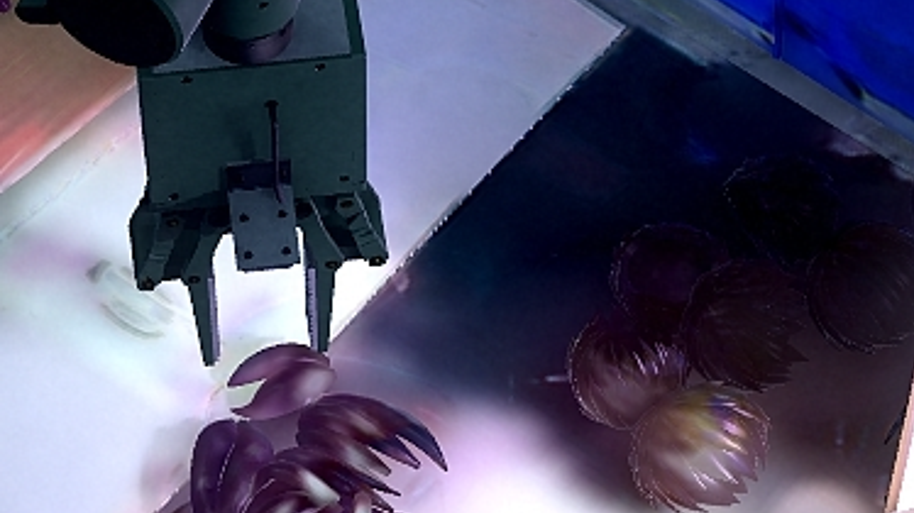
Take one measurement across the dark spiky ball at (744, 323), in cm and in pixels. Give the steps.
True size ≈ 5.7 cm
Opposite edges: (679, 323), (800, 323)
Size in the image = 800 - 679 = 121 px
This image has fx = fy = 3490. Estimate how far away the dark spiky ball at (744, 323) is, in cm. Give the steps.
Distance = focal length * true size / size in the image = 3490 * 5.7 / 121 = 164.4 cm
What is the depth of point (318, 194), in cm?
148.5
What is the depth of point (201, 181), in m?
1.463
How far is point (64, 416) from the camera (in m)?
1.618
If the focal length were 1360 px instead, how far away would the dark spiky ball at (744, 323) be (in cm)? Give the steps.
Distance = focal length * true size / size in the image = 1360 * 5.7 / 121 = 64.1 cm
